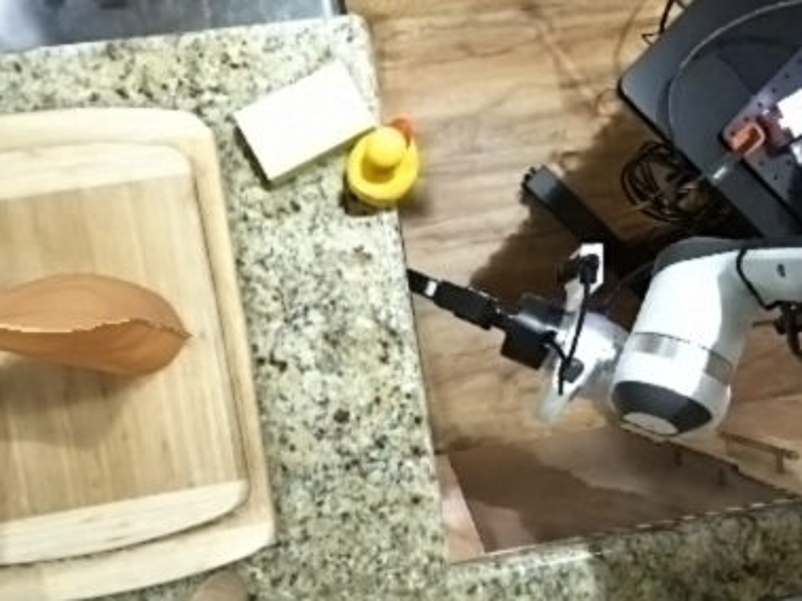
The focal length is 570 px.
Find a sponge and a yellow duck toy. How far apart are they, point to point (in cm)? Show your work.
Sponge: pixel (290, 132), depth ≈ 53.2 cm
Yellow duck toy: pixel (373, 178), depth ≈ 52.9 cm
Difference across the image ≈ 9.0 cm
Depth difference = 53.2 − 52.9 = 0.3 cm
Total distance = √(difference across the image² + depth difference²) = √(9.0² + 0.3²) = 9.0 cm
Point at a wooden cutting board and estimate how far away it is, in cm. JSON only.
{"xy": [216, 534], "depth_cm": 53.6}
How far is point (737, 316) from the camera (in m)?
0.491
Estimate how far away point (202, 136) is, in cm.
53.1
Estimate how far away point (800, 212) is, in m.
0.709
